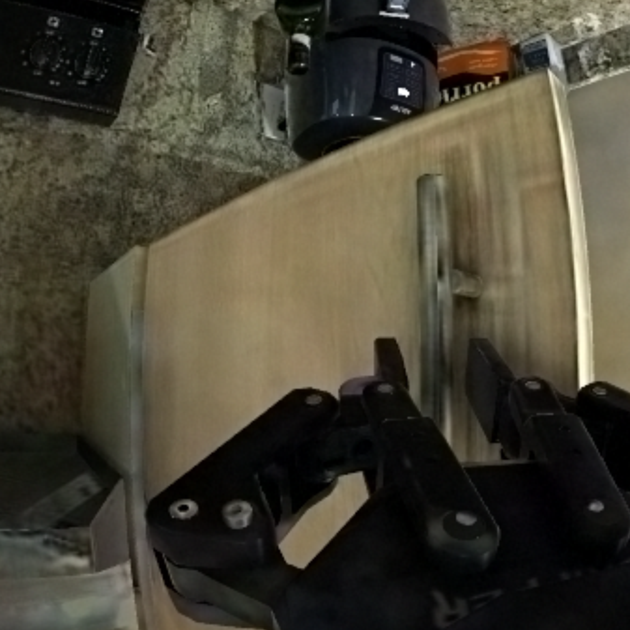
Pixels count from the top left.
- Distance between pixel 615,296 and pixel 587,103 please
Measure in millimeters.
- roughly 423 mm
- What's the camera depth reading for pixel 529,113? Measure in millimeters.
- roughly 174 mm
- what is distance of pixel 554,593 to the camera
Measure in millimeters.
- roughly 38 mm
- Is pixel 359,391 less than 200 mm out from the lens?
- yes
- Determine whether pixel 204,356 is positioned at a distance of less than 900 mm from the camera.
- yes
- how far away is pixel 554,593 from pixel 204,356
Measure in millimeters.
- roughly 338 mm
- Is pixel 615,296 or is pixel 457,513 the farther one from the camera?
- pixel 615,296
